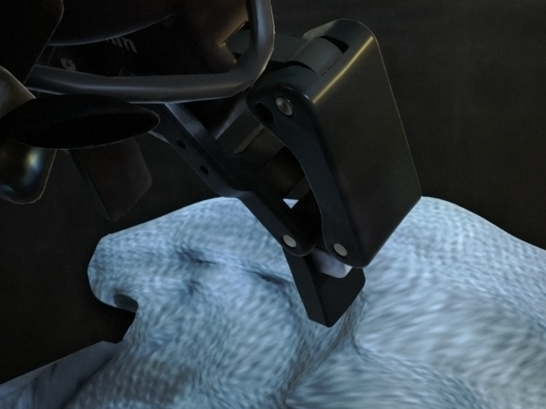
Q: Can you tell how far the spot at pixel (534, 165) is from the camera, in millimeters?
A: The depth is 579 millimeters.
Q: distance the spot at pixel (47, 154) and the spot at pixel (39, 178)
[millimeters]
A: Estimated: 4 millimeters.
Q: Estimate depth: the spot at pixel (288, 10). [millimeters]
A: Around 683 millimeters.
Q: the spot at pixel (31, 74) further than 300 millimeters from cam
Answer yes or no.
A: No.
Q: The spot at pixel (229, 380) is how far from the camera, in millimeters?
A: Close to 403 millimeters.
Q: Along the viewing direction, how far away is the spot at pixel (47, 154), in millimeters?
A: Around 146 millimeters.
Q: Kindly provide the distance between the spot at pixel (534, 165) and the spot at pixel (264, 200). [millimeters]
A: Best guess: 343 millimeters.
Q: the camera and the spot at pixel (264, 200) less than 130 millimeters apart? Answer yes or no.
A: No.
